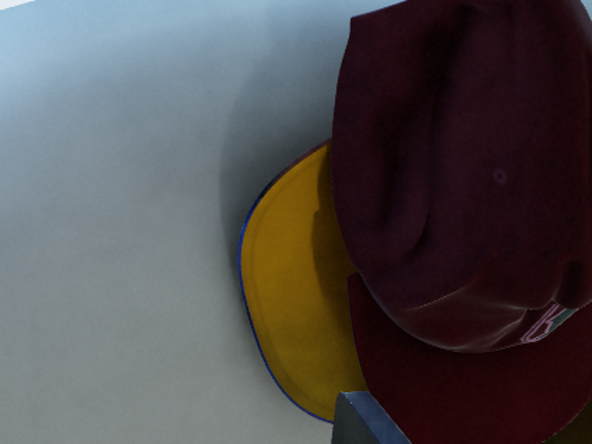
i need the depth for the maroon cap seen at (468, 272)
Answer: 23.1 cm
Say whether the spot at (390, 17) is located less than 35 cm from the camera that shot this. Yes or no?
Answer: yes
The spot at (293, 252) vs the spot at (441, 76), which is nearer the lens?
Answer: the spot at (441, 76)
the camera and the spot at (485, 426) more than 40 cm apart? Yes or no?
Answer: no
Need to know how much deeper the spot at (573, 391) is than the spot at (522, 162).
Answer: 13.7 cm
Along the viewing direction, how far away is the spot at (528, 359)?
Answer: 32.6 cm
What's the as-the-crow-flies distance from the spot at (293, 252) to the maroon cap seen at (468, 272)?
Answer: 11.7 cm
In the actual world, the spot at (528, 359) is how far from the spot at (573, 391)?
Answer: 5.4 cm
